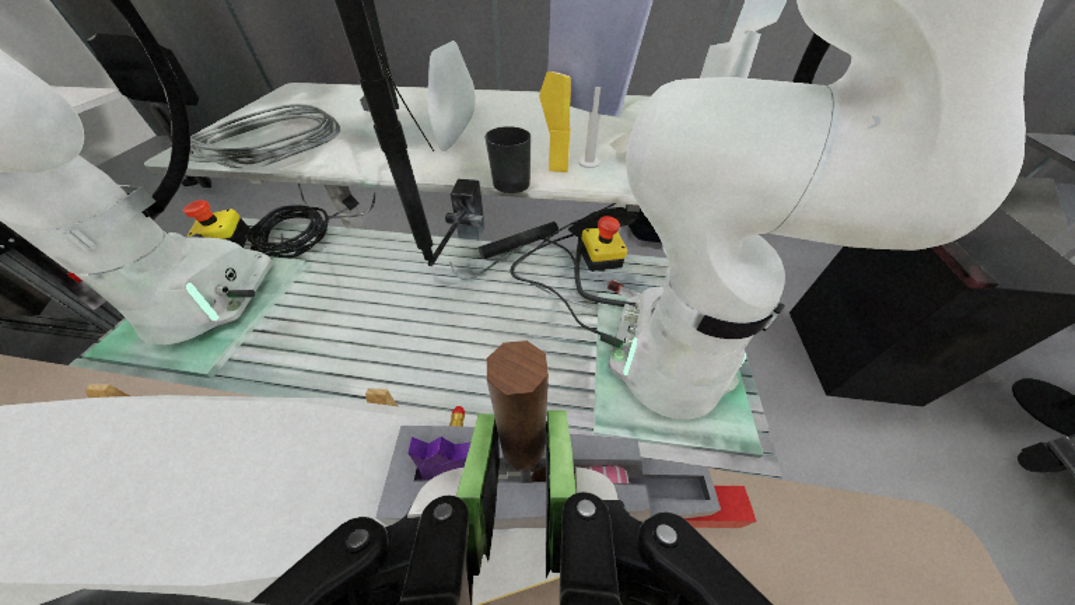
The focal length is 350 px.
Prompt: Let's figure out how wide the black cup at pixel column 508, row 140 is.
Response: Around 83 millimetres, I'd say.

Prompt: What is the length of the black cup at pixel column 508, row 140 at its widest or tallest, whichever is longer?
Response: I make the black cup at pixel column 508, row 140 about 135 millimetres.

